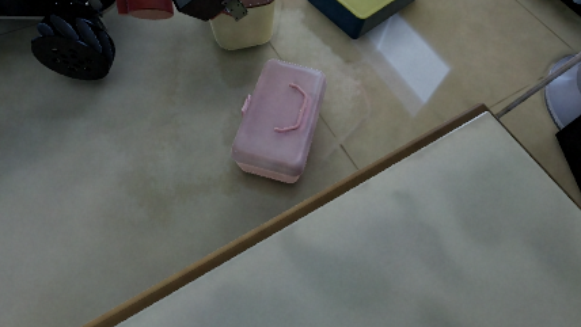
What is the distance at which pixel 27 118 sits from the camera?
2.481 ft

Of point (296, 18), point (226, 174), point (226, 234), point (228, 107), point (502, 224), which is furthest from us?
point (296, 18)

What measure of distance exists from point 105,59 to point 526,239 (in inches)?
32.18

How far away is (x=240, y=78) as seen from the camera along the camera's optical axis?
2.691ft

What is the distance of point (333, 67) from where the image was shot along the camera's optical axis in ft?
2.77

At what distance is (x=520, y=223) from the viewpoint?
0.25 m

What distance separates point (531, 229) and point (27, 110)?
96.9 cm

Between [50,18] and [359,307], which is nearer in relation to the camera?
[359,307]

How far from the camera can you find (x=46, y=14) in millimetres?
703

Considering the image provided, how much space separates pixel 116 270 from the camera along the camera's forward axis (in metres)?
0.64

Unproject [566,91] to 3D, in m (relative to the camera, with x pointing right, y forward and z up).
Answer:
(0.726, 0.792, 0.190)

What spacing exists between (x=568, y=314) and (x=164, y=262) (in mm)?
617

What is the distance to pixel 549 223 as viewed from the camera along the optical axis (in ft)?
0.82

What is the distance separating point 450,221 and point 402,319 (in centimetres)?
8.2

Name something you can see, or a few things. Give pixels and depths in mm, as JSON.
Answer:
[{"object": "lidded box", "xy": [357, 27], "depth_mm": 834}, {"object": "pink box", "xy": [278, 90], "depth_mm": 668}]

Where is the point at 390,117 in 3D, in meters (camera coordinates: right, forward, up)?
(0.256, 0.790, 0.119)

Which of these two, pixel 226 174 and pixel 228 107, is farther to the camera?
pixel 228 107

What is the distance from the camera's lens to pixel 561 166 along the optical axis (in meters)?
0.75
